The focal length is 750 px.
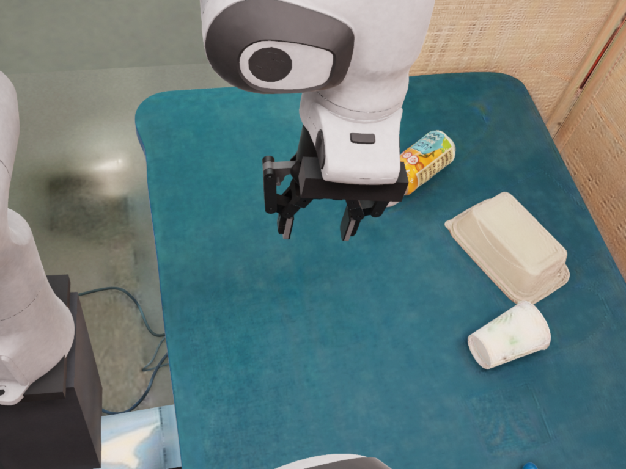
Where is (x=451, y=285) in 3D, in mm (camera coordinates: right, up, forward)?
(206, -76, 1114)

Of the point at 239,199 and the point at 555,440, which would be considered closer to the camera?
the point at 555,440

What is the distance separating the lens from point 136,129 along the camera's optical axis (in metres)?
1.214

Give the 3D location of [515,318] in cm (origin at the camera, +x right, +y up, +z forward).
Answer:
(27.6, -11.5, 102.2)

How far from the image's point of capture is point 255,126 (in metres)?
1.244

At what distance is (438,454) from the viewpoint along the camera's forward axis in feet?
3.162

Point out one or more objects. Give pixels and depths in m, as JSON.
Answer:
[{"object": "beige food container", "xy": [505, 234], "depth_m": 1.114}, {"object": "white paper cup", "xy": [504, 337], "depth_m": 1.008}]

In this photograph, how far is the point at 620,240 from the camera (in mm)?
1534

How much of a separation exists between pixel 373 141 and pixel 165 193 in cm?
59.0

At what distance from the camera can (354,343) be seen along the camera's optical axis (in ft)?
3.407

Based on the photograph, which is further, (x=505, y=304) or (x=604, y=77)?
(x=604, y=77)

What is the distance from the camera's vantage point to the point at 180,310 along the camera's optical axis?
1033 millimetres

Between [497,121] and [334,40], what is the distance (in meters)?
0.837

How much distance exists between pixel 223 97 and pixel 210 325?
0.434 meters

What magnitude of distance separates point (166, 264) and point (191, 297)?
0.065m

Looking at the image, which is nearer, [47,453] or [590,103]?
[47,453]

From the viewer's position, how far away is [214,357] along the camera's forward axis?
1.000 m

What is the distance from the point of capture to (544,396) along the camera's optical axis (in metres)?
1.030
